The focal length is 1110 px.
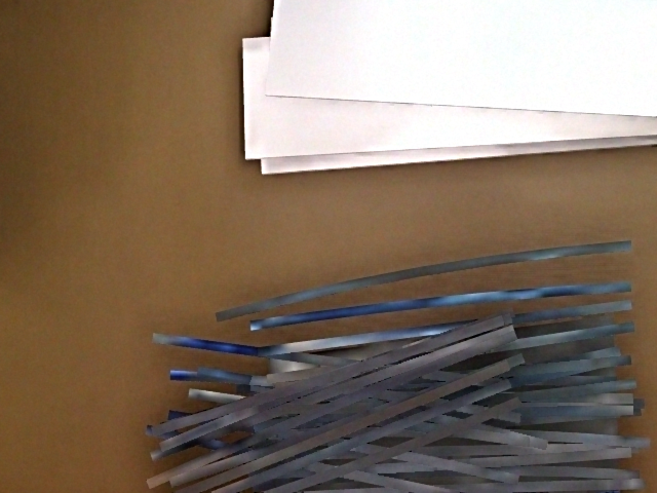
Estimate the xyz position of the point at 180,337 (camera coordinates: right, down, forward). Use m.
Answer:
(-0.034, 0.021, 0.257)

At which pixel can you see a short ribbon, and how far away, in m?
[499, 259], 0.252 m

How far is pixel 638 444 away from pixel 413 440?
4.9cm

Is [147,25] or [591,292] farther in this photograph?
[147,25]

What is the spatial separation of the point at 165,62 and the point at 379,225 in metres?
0.067

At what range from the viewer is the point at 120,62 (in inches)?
10.85

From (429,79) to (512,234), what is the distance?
41mm

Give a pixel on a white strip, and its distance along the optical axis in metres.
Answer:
(263,127), 0.264 metres

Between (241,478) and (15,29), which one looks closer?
(241,478)

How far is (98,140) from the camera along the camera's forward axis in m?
0.273

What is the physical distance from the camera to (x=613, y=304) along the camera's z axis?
250mm

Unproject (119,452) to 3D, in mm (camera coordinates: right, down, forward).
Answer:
(-49, 48, 259)

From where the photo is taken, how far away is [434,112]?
26.1 centimetres

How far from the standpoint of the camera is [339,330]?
25.9 cm

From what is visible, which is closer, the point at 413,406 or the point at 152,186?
the point at 413,406

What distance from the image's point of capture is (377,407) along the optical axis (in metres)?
0.251

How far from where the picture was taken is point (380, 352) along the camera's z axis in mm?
256

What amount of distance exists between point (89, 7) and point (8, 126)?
0.118 ft

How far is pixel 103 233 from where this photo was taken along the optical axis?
269 mm
